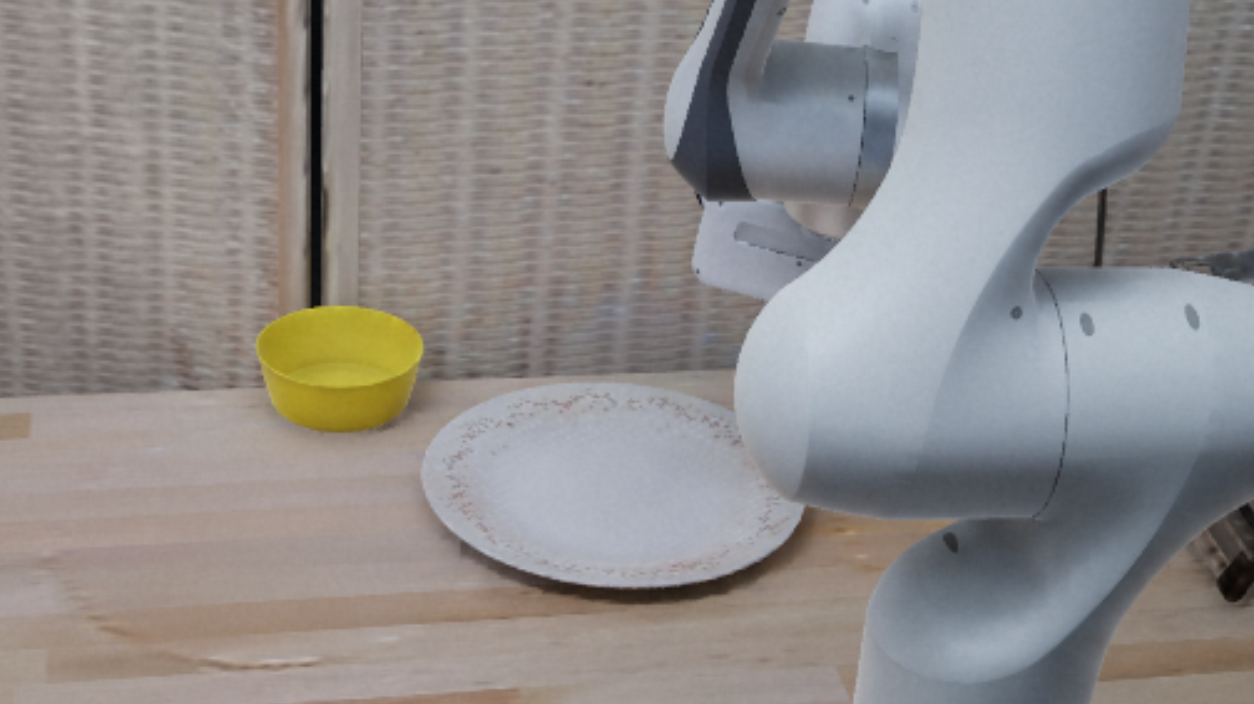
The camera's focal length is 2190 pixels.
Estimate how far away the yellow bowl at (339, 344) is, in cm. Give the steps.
True span ≈ 11.0 cm
Edges: (261, 369), (418, 369)
Span in pixels = 418 - 261 = 157 px
Distance from the camera = focal length × true span / span in pixels = 2190 × 11.0 / 157 = 153.4 cm
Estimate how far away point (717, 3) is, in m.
1.23
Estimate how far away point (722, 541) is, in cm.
146.8
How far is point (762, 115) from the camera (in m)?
1.26
